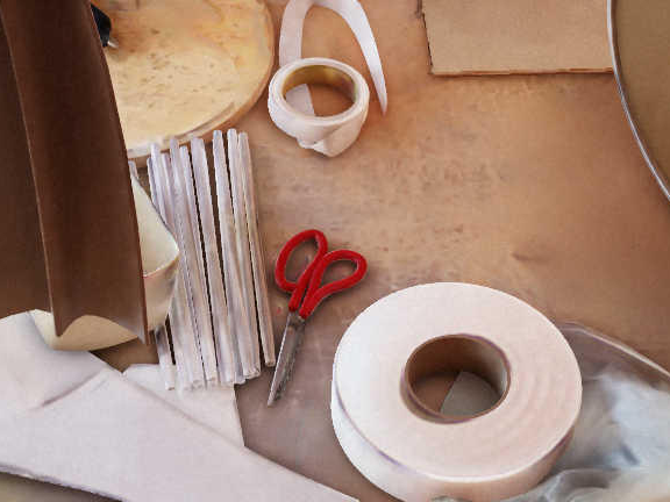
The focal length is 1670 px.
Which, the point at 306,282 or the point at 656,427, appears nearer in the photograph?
the point at 656,427

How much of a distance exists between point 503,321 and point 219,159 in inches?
13.31

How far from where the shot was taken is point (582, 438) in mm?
1415

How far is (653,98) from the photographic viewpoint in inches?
62.35

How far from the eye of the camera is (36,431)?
4.630ft

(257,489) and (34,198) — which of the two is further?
(257,489)

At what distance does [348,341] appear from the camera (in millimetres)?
1441

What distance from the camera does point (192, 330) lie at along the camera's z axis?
58.30 inches

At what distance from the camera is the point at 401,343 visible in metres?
1.442

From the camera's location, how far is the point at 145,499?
1371 mm

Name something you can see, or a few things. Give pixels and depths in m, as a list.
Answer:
- small white tape roll [299, 122]: 1.652 m
- glue sticks [229, 234]: 1.555 m
- red handled scissors [294, 338]: 1.495 m
- large white tape roll [513, 331]: 1.454 m

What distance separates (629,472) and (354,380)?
241mm

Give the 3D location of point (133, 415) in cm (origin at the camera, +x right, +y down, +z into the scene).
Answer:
(-17.3, 14.1, 142.8)

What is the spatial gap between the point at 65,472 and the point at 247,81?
1.632 feet

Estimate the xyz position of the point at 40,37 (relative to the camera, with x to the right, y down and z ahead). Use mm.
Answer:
(-159, -115, 899)

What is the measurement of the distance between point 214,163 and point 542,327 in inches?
14.66

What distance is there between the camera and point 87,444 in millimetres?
1405

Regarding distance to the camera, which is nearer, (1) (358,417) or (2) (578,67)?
(1) (358,417)
